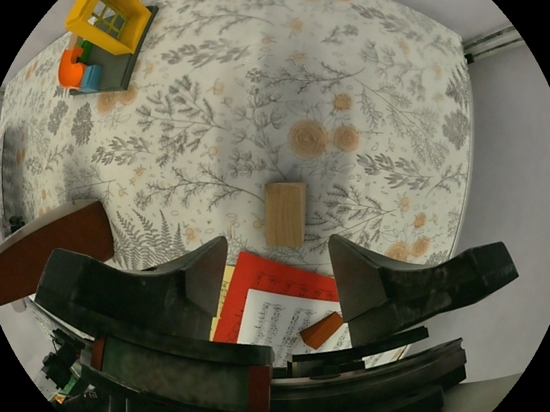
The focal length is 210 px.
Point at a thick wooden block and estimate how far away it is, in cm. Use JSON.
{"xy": [289, 222], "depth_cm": 19.1}
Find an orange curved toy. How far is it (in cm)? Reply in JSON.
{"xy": [77, 81], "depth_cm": 13.7}
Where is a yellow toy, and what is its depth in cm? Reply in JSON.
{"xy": [124, 37], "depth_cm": 14.6}
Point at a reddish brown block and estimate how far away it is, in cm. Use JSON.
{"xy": [316, 331], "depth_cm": 23.3}
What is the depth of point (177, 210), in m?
0.213
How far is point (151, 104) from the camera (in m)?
0.185
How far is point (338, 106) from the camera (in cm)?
18.9
